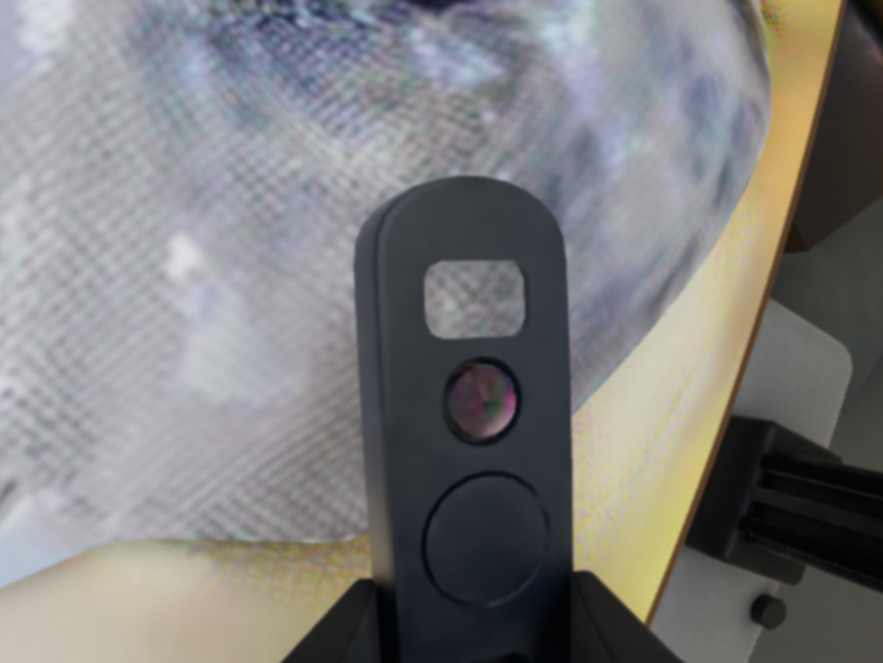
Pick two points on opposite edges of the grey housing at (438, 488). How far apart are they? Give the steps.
True size ~ 2.9 cm
Opposite edges: (365, 492), (572, 482)
Size in the image = sqrt((572 - 365)**2 + (492 - 482)**2) = 207 px
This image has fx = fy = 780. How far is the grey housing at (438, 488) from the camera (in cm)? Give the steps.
Distance from the camera = focal length * true size / size in the image = 780 * 2.9 / 207 = 10.9 cm
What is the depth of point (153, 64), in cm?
13.3
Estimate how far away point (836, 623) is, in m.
1.22
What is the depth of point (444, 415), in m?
0.10
